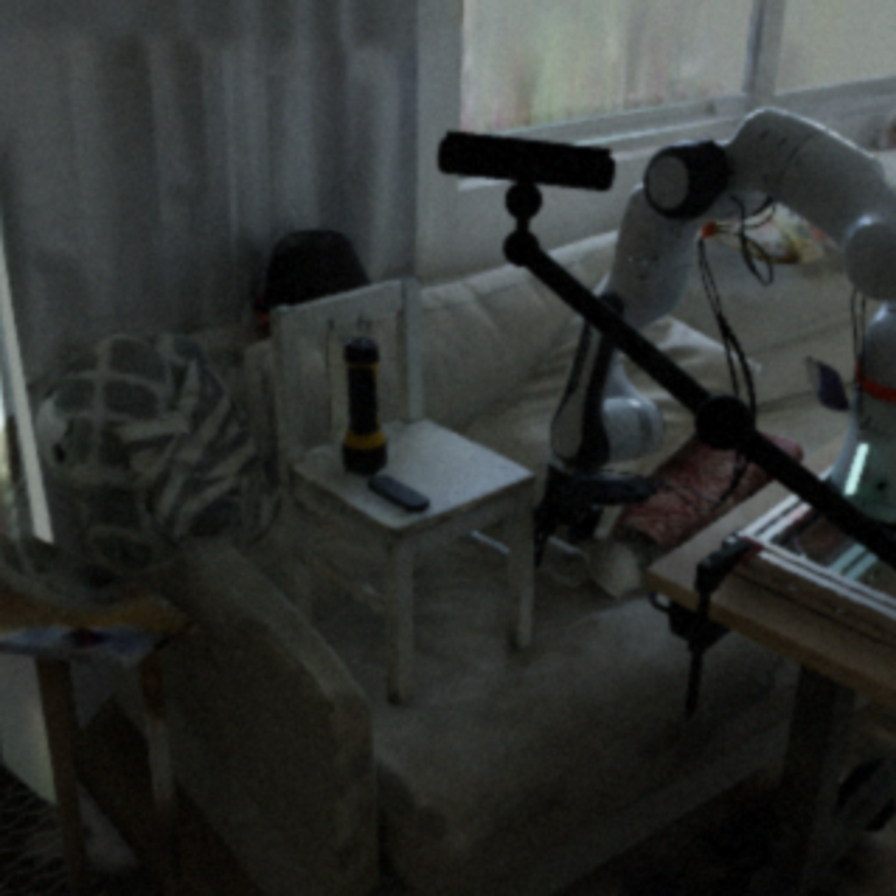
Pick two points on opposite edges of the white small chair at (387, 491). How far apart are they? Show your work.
Actual size ≈ 38.9 cm
Edge pixels: (280, 498), (533, 483)
Apparent size = sqrt((533 - 280)^2 + (498 - 483)^2) = 253 px
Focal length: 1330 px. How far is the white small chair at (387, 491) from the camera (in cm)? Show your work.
Depth = focal length * actual size / apparent size = 1330 * 38.9 / 253 = 204.5 cm
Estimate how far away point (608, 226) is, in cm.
289.4
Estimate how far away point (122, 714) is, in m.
2.483
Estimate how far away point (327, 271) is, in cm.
231.0
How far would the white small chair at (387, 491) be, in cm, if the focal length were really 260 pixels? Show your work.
Depth = focal length * actual size / apparent size = 260 * 38.9 / 253 = 40.0 cm
